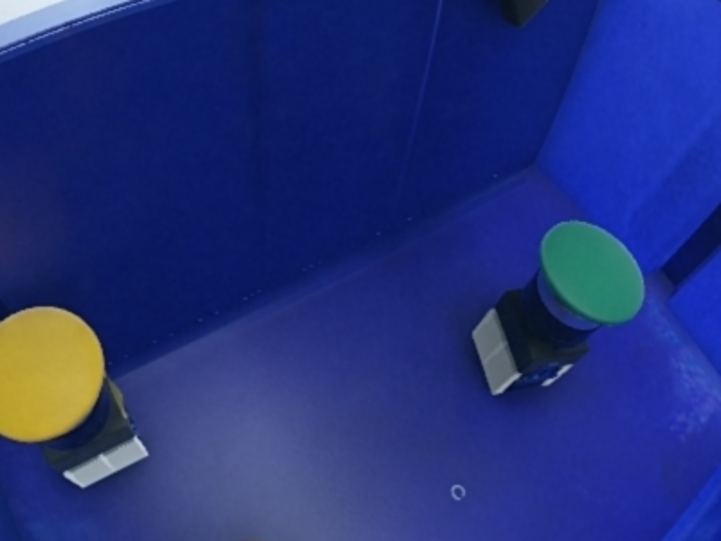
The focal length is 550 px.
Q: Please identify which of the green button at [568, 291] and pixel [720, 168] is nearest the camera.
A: The green button at [568, 291] is closer.
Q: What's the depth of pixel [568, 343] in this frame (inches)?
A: Maybe 7.5 inches.
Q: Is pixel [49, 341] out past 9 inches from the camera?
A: Nope
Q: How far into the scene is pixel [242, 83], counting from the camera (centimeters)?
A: I'd say 14.2 centimeters.
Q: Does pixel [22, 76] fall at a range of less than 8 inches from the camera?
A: Yep
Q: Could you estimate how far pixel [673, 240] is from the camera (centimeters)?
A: 25.6 centimeters.
